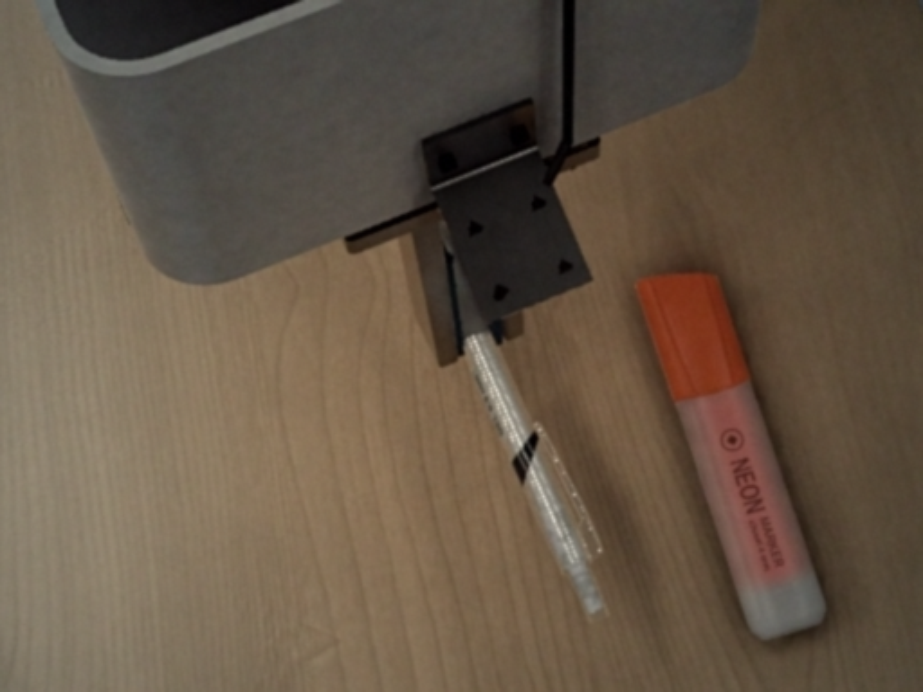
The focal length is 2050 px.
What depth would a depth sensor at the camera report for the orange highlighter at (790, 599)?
Depth: 61 centimetres.

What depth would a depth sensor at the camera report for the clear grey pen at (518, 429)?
Depth: 58 centimetres.

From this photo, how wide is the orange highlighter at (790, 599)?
About 2 centimetres, judging by the image.

